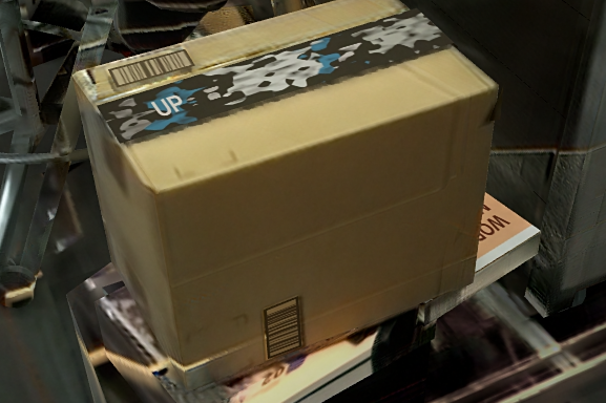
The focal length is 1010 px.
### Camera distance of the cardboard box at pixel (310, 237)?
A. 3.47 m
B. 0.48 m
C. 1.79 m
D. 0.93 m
D.

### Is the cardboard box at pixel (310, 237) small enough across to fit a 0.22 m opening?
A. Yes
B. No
B.

